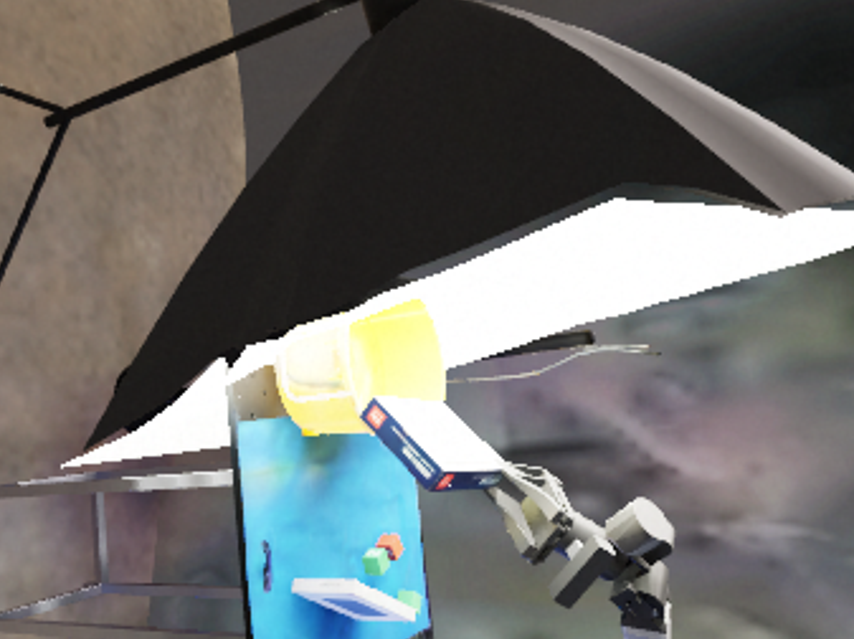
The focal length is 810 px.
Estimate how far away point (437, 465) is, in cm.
94.9
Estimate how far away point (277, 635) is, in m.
1.064
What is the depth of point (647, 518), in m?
1.003
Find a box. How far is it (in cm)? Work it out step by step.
Pixel: (447, 467)
Edge pixels: (383, 395), (477, 489)
Span in pixels = sqrt((477 - 383)**2 + (489 - 395)**2) = 133 px
True span ~ 16.9 cm
Distance from the camera = focal length * true span / span in pixels = 810 * 16.9 / 133 = 102.9 cm
